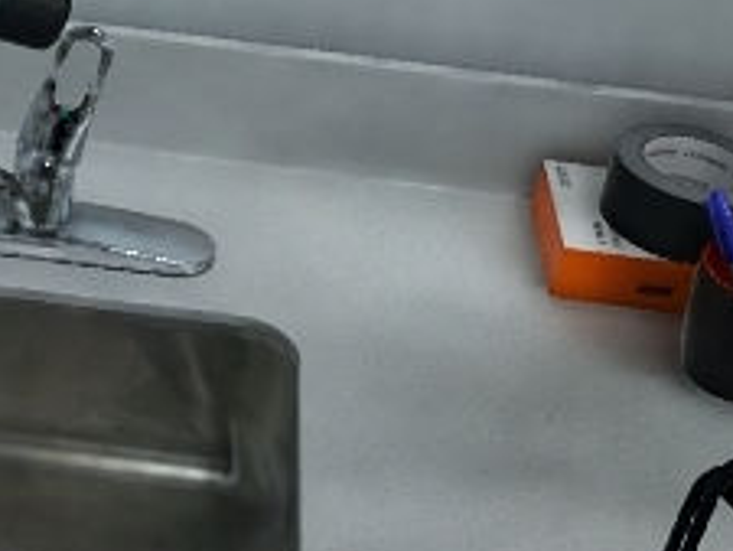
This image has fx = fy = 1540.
Input: Say how much deeper the surface at <343, 47> sits than the faucet near <50, 148>. Roughly is fine.
Output: Roughly 16 centimeters
Input: Say how much deeper the surface at <265, 418> sits than the surface at <431, 549>. Roughly is fine.
Output: Roughly 21 centimeters
Input: Say how much deeper the surface at <662, 259> sits than the surface at <444, 493>. Roughly is fine.
Output: Roughly 18 centimeters
Input: Say how much deeper the surface at <379, 226> sits than the surface at <333, 458>. Roughly is fine.
Output: Roughly 23 centimeters
